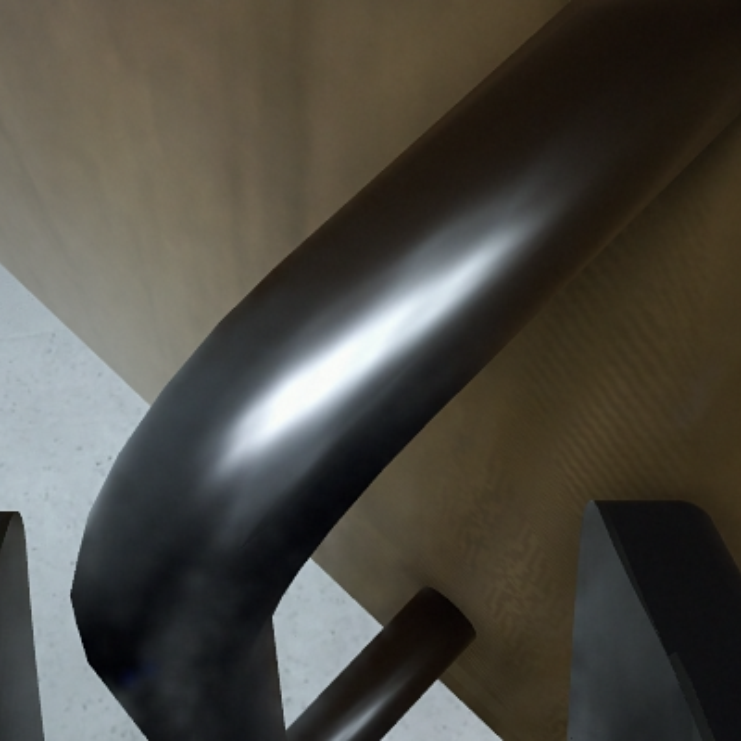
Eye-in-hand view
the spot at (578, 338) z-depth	80 mm.
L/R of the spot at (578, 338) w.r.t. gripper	Right.
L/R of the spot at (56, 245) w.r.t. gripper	Left.
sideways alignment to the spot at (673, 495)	23 mm right.
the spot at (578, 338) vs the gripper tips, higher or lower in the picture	Higher.
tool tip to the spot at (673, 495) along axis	6 mm.
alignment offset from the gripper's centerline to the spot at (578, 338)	16 mm right; 19 mm up.
